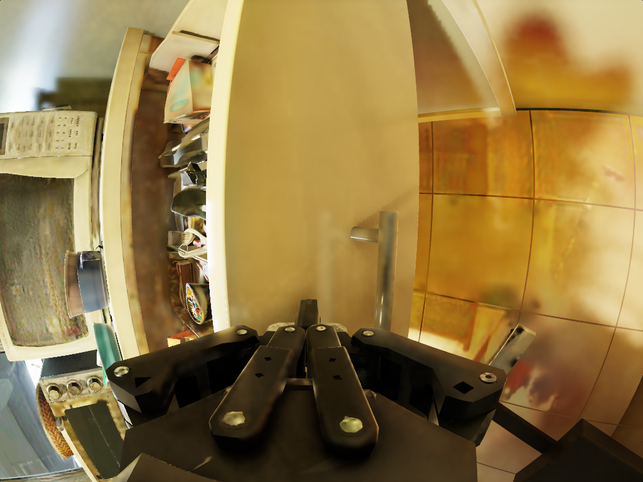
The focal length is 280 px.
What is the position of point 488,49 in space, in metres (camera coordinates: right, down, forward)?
(0.315, -0.361, 0.364)

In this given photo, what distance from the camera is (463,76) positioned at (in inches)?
20.64

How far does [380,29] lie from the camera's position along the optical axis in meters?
0.190

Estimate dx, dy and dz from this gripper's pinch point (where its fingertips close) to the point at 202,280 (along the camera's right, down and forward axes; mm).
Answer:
(-240, 39, 381)

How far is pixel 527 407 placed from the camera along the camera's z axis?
26.19 inches

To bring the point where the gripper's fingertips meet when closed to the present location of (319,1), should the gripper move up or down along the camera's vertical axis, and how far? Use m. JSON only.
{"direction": "up", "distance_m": 0.204}

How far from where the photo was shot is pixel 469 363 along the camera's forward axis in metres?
0.073

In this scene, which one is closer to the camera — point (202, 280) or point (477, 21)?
point (477, 21)

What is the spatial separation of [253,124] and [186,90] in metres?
0.350

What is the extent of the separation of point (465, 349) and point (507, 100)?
826 millimetres

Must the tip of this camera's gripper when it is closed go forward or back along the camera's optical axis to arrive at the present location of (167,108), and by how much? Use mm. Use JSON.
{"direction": "forward", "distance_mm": 242}

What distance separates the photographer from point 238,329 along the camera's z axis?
0.102 metres

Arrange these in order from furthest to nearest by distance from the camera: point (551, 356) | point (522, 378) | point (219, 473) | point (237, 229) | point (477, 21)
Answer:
point (522, 378)
point (551, 356)
point (477, 21)
point (237, 229)
point (219, 473)

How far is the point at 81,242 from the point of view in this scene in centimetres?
41.9

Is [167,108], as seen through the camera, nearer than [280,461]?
No

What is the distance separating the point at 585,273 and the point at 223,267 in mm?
945

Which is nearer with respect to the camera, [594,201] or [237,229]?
[237,229]

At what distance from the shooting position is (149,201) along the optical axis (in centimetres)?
51.5

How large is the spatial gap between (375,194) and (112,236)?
40.1 centimetres

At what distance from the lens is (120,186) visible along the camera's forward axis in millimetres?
354

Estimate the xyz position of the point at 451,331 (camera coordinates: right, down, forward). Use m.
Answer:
(0.469, 0.326, 0.889)

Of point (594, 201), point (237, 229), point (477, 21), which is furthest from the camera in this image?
point (594, 201)

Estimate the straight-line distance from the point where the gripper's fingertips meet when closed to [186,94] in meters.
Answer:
0.402

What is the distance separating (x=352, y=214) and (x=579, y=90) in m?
0.786

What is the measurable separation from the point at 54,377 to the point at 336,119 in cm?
79.3

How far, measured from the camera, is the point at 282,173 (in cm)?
13.7

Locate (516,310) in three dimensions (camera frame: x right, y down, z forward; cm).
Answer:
(63.1, 22.7, 72.2)
